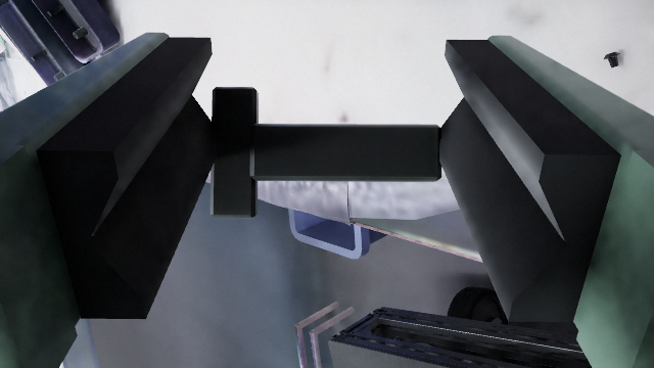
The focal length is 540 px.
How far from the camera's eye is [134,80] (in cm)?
7.2

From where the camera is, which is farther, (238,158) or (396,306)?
(396,306)

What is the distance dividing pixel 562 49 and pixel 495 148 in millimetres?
140

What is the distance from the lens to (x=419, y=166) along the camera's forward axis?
3.93 inches

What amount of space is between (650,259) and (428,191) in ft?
0.699

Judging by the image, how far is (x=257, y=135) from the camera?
10.0cm

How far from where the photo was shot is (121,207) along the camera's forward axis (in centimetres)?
6.5

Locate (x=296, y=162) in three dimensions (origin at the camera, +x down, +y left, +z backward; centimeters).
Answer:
(-0.4, 0.6, -10.0)

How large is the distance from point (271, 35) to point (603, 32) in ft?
0.598

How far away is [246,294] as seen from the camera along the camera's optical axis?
1.746 meters

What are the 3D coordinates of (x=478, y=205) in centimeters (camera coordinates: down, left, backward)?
(0.3, -2.2, -7.7)

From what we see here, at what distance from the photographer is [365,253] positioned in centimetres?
105.0

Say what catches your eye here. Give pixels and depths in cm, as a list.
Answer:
- black t-shaped block (237, 121): 10.1 cm

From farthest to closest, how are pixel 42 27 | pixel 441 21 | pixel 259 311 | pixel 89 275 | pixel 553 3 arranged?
pixel 259 311 → pixel 42 27 → pixel 441 21 → pixel 553 3 → pixel 89 275

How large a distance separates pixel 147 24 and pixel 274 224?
1.153 m

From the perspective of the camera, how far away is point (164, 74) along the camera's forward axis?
0.247 feet

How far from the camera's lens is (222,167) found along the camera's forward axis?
101 millimetres

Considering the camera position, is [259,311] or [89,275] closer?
[89,275]
